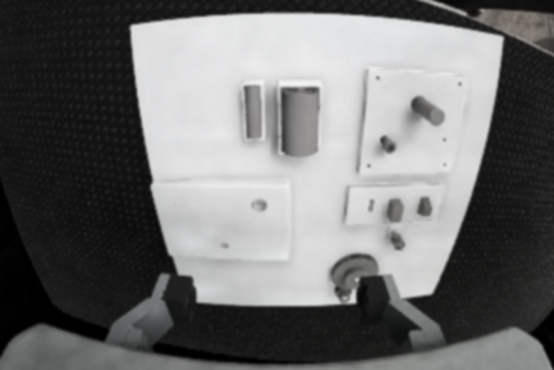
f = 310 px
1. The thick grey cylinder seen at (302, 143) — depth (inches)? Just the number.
10.6
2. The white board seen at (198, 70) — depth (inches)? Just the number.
10.7
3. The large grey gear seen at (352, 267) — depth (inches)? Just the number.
14.3
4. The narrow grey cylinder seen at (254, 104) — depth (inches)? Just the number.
10.7
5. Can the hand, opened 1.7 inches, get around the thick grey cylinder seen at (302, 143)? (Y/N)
Y
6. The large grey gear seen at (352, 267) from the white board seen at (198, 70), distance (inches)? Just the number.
11.5
